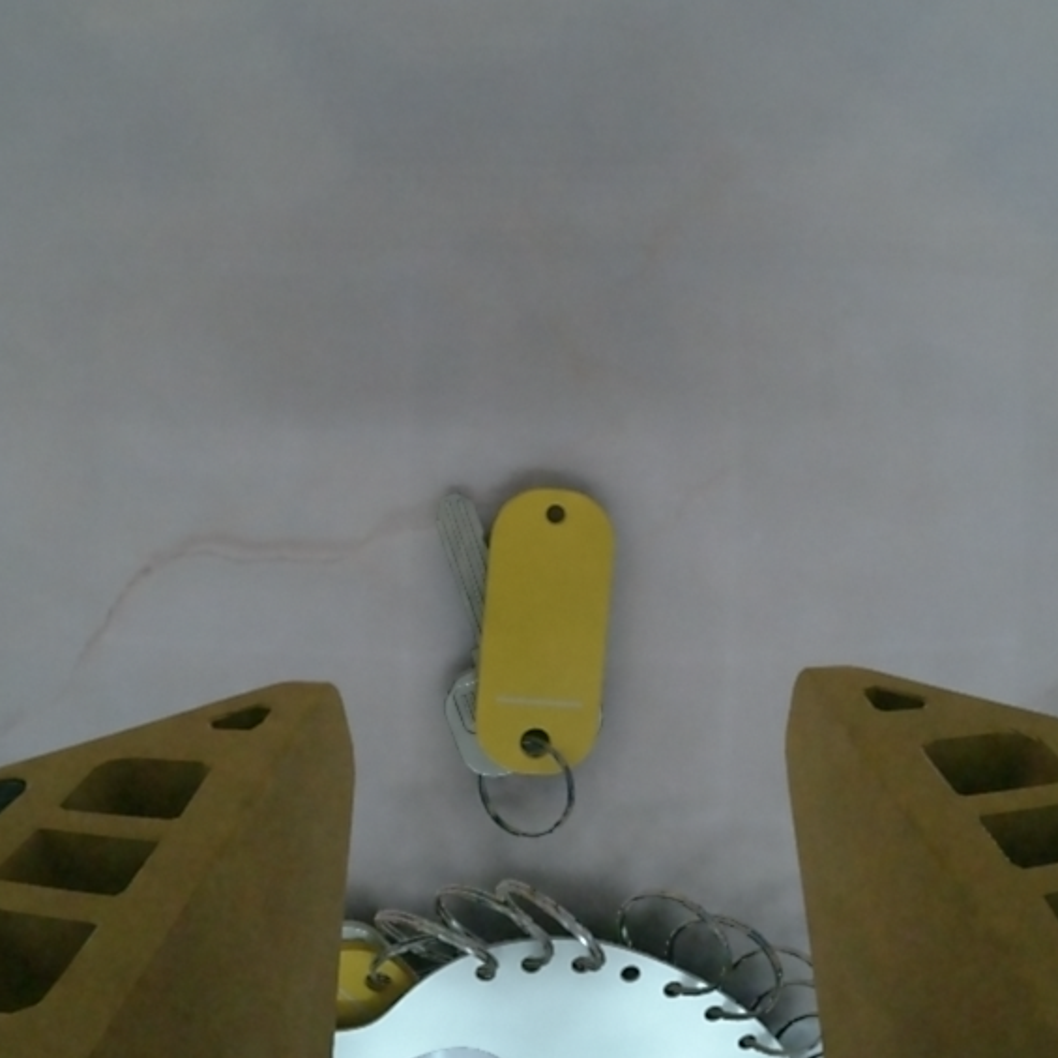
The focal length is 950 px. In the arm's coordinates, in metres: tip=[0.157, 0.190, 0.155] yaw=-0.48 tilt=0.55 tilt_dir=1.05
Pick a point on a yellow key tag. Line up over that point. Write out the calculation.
Yellow key tag: at (547, 579)
Where the gripper would land: (553, 623)
Error right in the image ≈ -0.002 m
Error up in the image ≈ 0.008 m
Image right, in the arm's axes = (cos(yaw), sin(yaw)) = (cos(-0.48), sin(-0.48)) = (0.887, -0.462)
Image up, in the arm's axes = (-sin(yaw), cos(yaw)) = (0.462, 0.887)
Move = error right · image right + error up · image up = -0.002 · (0.887, -0.462) + 0.008 · (0.462, 0.887) = (0.002, 0.008) m
Goal = tip + move = (0.157, 0.190) + (0.002, 0.008) = (0.159, 0.198) m
Distance to move = √(0.002² + 0.008²) = 0.008 m
Lined up before moving (within 0.02 m)? 0.008 < 0.02, so yes
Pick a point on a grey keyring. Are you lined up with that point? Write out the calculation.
Grey keyring: at (558, 1042)
Where the gripper would land: (553, 623)
Error right in the image ≈ -0.002 m
Error up in the image ≈ -0.081 m
Image right, in the arm's axes = (cos(yaw), sin(yaw)) = (cos(-0.48), sin(-0.48)) = (0.887, -0.462)
Image up, in the arm's axes = (-sin(yaw), cos(yaw)) = (0.462, 0.887)
Move = error right · image right + error up · image up = -0.002 · (0.887, -0.462) + (-0.081) · (0.462, 0.887) = (-0.039, -0.071) m
Goal = tip + move = (0.157, 0.190) + (-0.039, -0.071) = (0.118, 0.119) m
Distance to move = √((-0.039)² + (-0.071)²) = 0.081 m
Lined up (within 0.02 m)? 0.081 ≥ 0.02, so no
